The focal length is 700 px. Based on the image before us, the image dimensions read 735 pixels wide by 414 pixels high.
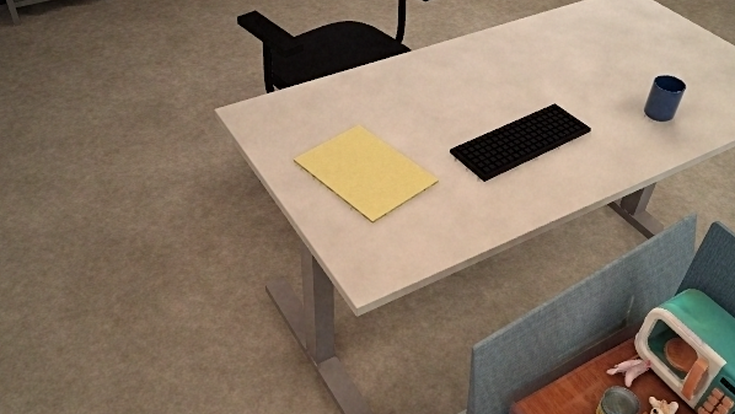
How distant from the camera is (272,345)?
216.1 cm

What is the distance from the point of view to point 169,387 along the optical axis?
204.6cm

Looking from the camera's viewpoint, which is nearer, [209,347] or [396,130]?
[396,130]

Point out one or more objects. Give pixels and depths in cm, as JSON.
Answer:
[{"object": "dark blue cup", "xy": [664, 90], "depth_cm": 177.6}, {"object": "computer keyboard", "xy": [477, 152], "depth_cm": 169.3}]

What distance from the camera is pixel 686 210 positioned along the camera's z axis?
8.702ft

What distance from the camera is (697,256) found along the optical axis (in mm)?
1305

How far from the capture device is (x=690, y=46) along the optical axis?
2124mm

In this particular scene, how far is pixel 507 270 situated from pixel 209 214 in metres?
1.086

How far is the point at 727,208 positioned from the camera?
266.8 cm

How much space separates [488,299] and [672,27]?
3.397 ft

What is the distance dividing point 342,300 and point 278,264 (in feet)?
0.882

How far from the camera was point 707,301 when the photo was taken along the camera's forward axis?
1.282 meters

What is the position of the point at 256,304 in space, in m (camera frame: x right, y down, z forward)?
(-0.361, 0.315, 2.278)

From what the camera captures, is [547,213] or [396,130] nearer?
[547,213]

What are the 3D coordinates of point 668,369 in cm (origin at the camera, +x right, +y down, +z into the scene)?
(56.2, 30.4, 131.4)

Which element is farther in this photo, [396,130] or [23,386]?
[23,386]

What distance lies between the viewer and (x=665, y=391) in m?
1.318

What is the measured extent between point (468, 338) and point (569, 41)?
962mm
